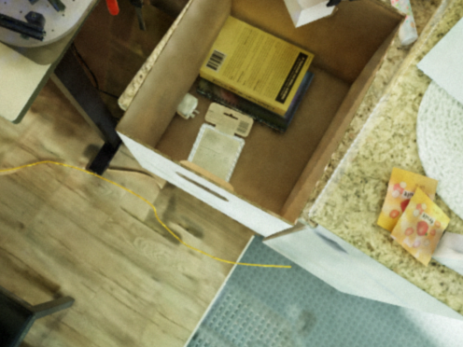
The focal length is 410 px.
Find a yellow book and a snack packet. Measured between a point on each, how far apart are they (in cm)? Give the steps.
Yellow book: pixel (238, 44), depth ≈ 87.8 cm
Snack packet: pixel (423, 214), depth ≈ 72.5 cm
Difference across the image ≈ 47.4 cm
Depth difference = 87.8 − 72.5 = 15.3 cm
Straight-line distance = √(difference across the image² + depth difference²) = √(47.4² + 15.3²) = 49.8 cm
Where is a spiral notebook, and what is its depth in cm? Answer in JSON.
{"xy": [247, 105], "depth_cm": 89.3}
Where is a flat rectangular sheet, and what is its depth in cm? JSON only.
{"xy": [453, 61], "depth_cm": 78.4}
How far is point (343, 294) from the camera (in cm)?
168.2
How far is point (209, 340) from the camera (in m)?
1.668
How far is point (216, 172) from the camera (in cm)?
86.6
